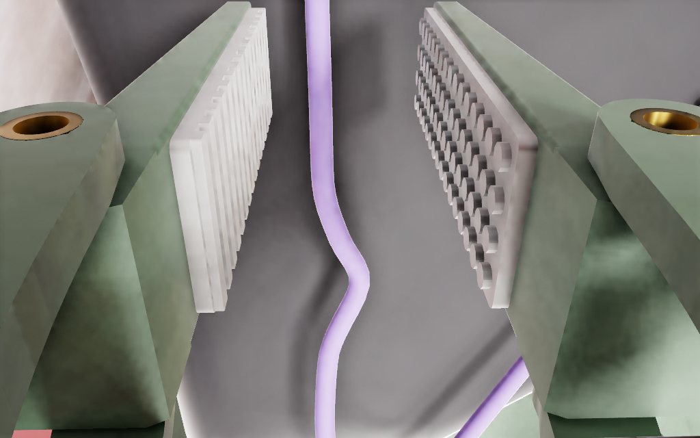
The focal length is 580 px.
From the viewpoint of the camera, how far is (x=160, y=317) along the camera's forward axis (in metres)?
0.053

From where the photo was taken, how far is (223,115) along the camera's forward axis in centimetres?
6.9

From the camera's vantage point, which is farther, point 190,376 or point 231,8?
point 190,376

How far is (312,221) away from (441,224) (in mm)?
37

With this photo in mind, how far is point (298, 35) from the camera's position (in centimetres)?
14.1

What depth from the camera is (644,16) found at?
15.5 cm

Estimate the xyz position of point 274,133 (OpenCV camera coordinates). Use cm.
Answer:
(-1.9, -2.2, 14.8)

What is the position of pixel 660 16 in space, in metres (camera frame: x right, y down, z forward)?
(0.084, -0.055, 0.156)

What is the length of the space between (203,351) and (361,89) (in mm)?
87

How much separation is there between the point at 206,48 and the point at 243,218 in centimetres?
2.5

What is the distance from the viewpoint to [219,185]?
0.066m

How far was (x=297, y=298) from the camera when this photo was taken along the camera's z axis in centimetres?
16.4

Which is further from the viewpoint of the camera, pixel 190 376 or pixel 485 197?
pixel 190 376

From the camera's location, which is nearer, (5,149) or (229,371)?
(5,149)

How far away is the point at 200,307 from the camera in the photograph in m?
0.066

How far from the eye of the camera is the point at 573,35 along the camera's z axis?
0.153m

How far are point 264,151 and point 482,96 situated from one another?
3.42 inches

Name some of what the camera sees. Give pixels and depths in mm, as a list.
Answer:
- purple wire hanger (357, 272): 144 mm
